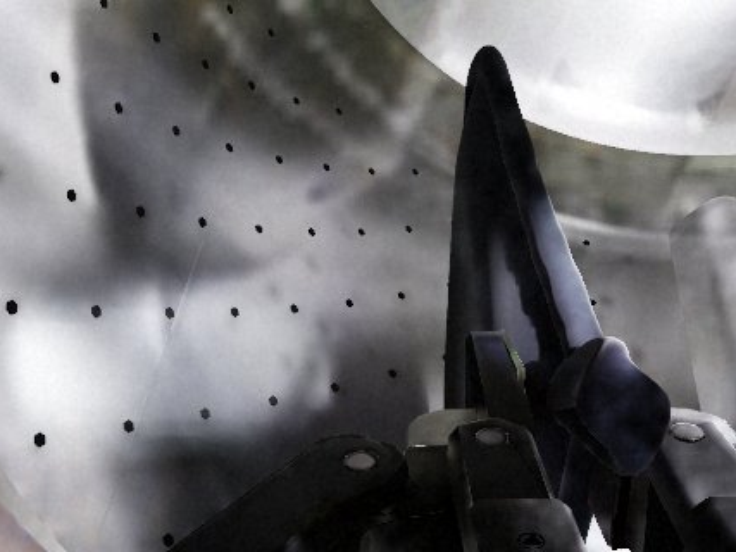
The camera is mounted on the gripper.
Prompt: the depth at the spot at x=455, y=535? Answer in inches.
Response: I'd say 4.8 in.

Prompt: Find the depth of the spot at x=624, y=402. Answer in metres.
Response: 0.116 m or so.

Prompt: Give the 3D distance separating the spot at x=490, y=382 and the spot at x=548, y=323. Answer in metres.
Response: Close to 0.017 m.

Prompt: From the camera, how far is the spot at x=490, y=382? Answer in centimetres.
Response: It's about 14.7 cm away.

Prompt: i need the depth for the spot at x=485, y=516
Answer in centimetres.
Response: The depth is 10.0 cm.

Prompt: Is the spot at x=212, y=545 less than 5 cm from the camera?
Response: No

